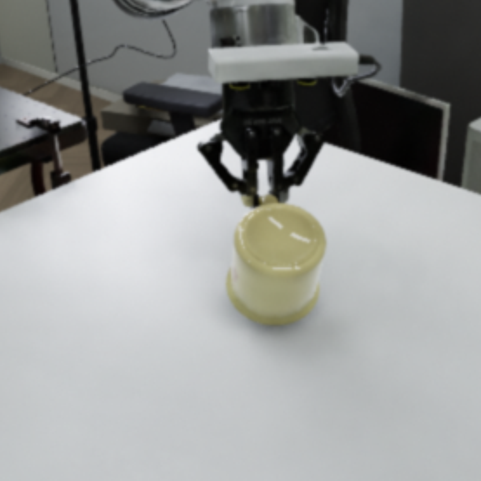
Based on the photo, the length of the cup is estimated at 12.2 cm.
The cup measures 8.2 cm across.
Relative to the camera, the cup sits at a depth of 59.0 cm.
